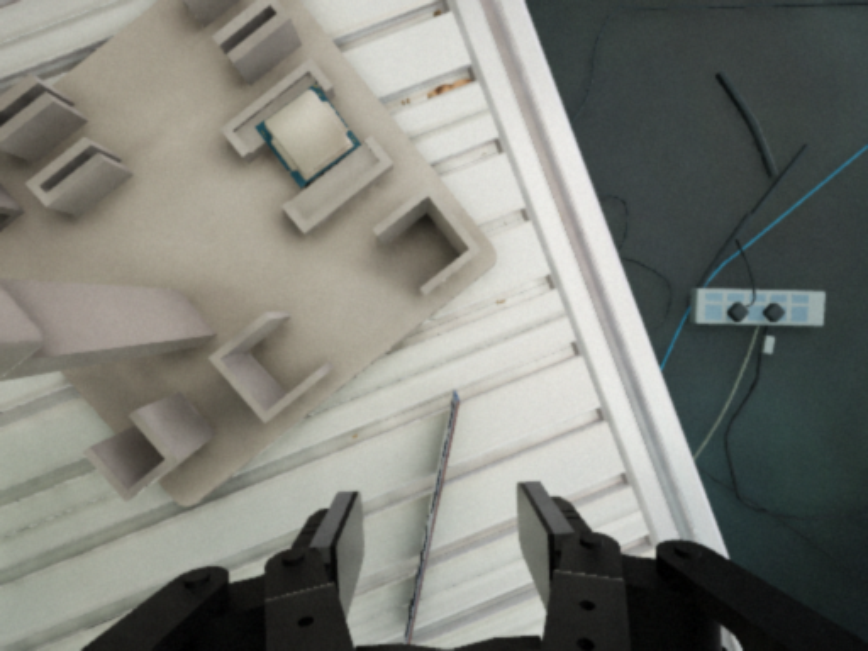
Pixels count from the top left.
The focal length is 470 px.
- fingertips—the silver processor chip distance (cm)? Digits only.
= 18.5
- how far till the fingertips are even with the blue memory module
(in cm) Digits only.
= 8.9
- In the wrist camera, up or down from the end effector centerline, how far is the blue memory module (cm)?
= down: 6.2
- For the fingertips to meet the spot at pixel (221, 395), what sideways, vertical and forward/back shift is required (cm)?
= left: 11.3; up: 2.0; forward: 10.5
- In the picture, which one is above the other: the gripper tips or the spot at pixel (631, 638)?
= the gripper tips
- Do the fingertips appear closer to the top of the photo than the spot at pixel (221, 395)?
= no
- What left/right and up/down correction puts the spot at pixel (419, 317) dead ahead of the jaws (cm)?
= left: 0.8; up: 6.1
